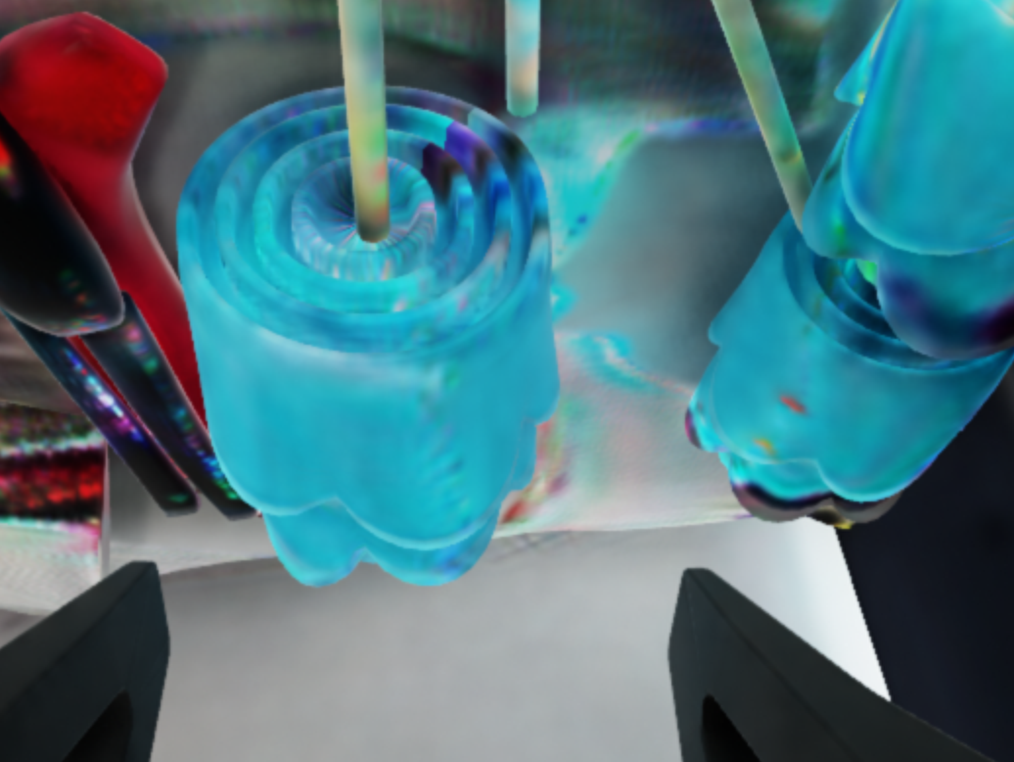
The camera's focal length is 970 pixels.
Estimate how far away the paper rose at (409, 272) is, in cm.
11.3
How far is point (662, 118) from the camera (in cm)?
15.1
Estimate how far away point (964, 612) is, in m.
0.251
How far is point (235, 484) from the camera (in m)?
0.135
